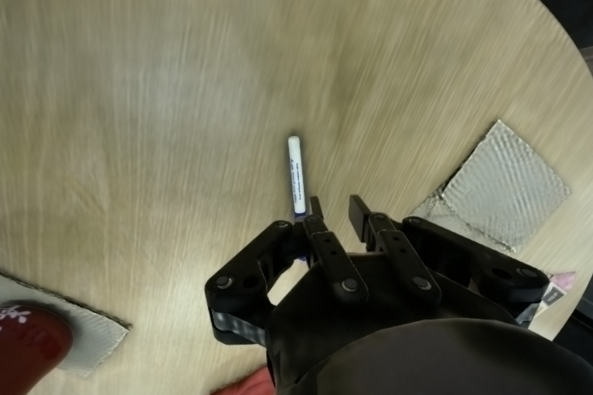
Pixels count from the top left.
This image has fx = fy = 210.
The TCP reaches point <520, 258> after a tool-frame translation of 28.1 cm right, 11.8 cm down and 7.6 cm forward.
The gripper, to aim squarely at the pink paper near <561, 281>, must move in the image down.
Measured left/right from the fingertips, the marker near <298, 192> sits 2.9 cm left.
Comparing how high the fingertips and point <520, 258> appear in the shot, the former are higher.
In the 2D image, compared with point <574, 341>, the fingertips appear higher.
